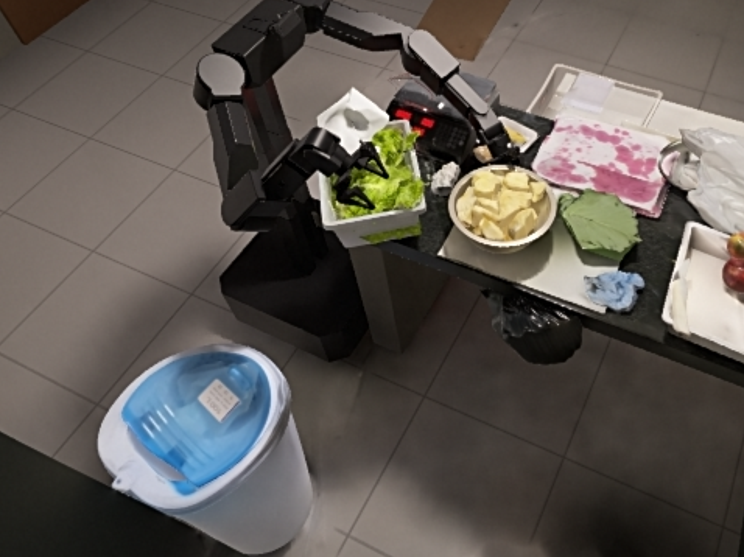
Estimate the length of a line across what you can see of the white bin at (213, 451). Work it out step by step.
True size ≈ 48.2 cm
Edges: (180, 518), (262, 354)
Apparent size = √((262 − 180)² + (518 − 354)²) = 183 px
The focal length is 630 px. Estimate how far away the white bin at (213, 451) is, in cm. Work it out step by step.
Depth = focal length × true size / apparent size = 630 × 48.2 / 183 = 165.9 cm
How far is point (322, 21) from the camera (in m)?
1.857
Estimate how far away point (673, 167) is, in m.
1.971
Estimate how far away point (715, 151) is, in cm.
180.5
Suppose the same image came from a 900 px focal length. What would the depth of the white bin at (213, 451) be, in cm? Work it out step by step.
Depth = focal length × true size / apparent size = 900 × 48.2 / 183 = 237.0 cm
